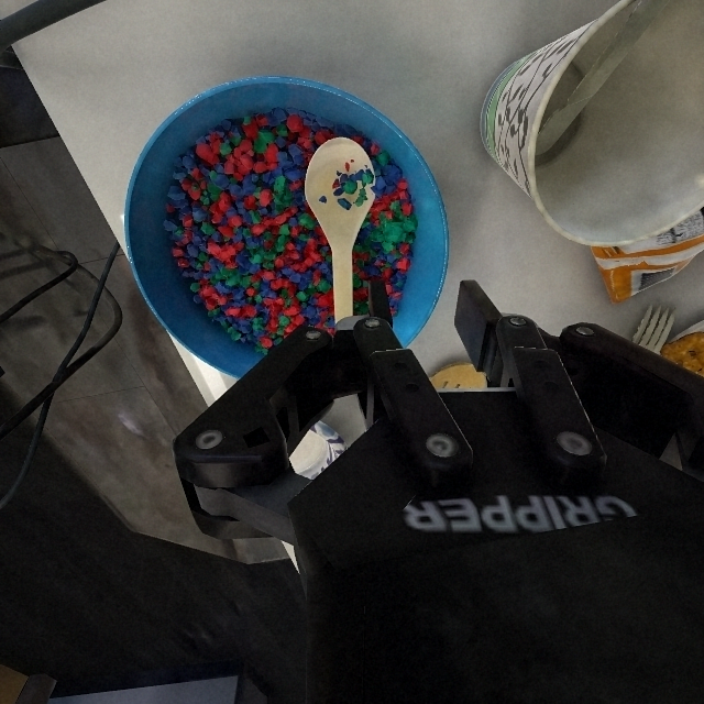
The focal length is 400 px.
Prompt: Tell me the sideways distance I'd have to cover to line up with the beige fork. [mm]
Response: 212 mm right

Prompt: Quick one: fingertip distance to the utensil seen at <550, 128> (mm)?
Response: 125 mm

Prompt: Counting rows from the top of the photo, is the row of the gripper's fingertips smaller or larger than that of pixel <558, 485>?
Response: smaller

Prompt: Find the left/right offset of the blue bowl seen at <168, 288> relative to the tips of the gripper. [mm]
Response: 140 mm left

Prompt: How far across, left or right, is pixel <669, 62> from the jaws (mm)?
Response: 110 mm right

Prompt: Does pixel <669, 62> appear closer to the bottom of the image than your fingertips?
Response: no

